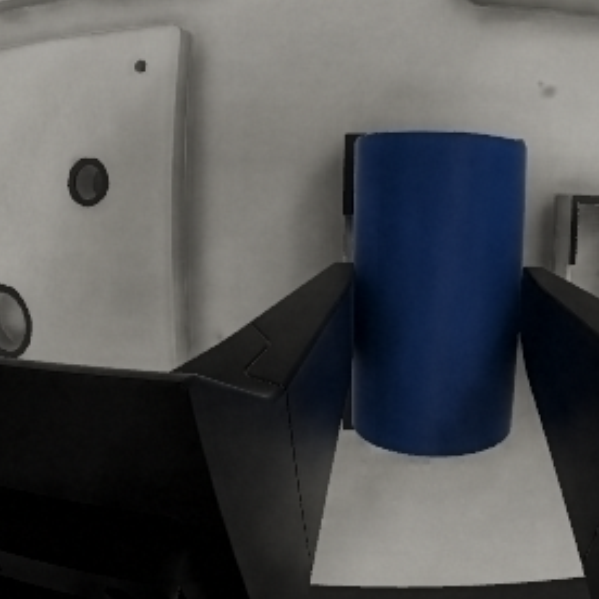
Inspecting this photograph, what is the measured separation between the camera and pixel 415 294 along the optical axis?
0.305 feet

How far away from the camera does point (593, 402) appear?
0.07m

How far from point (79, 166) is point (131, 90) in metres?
0.02

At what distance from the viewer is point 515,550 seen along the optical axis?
0.15 meters

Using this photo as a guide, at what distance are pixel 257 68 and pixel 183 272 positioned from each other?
2.18 inches

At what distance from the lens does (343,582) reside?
0.16 meters

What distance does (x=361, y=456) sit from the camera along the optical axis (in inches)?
5.82

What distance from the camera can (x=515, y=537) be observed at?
145 millimetres

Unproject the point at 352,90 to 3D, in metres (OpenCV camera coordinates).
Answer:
(0.012, -0.052, 0.132)

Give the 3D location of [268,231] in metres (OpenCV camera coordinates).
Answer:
(-0.008, -0.017, 0.141)

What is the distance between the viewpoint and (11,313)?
0.517 feet

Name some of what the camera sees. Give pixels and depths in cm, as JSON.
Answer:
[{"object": "large blue cylinder", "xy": [443, 341], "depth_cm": 9.3}]

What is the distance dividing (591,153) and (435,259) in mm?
68

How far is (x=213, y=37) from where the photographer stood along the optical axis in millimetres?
135
